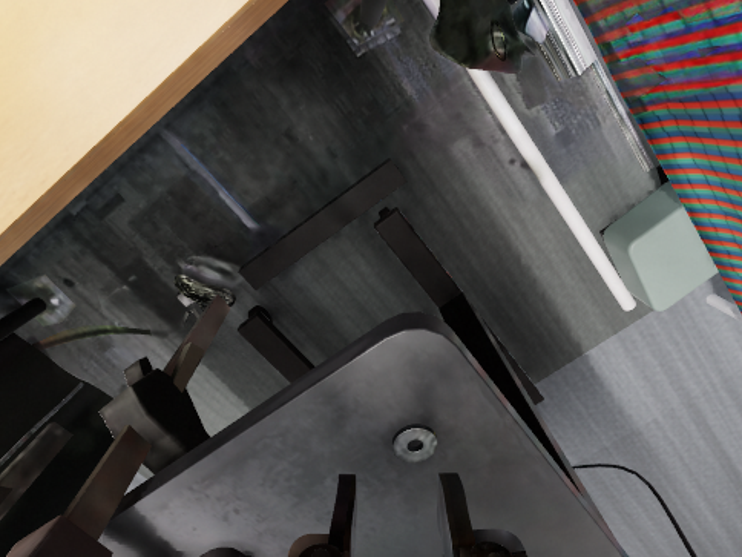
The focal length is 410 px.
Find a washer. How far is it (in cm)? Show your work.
Location: (423, 450)
Edges: (392, 443), (436, 443)
Apparent span = 436 - 392 = 44 px
True span ≈ 2.0 cm
Depth = focal length * true span / apparent span = 410 * 2.0 / 44 = 18.6 cm
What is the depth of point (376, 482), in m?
0.20
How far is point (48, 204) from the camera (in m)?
0.15
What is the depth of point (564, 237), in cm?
106.8
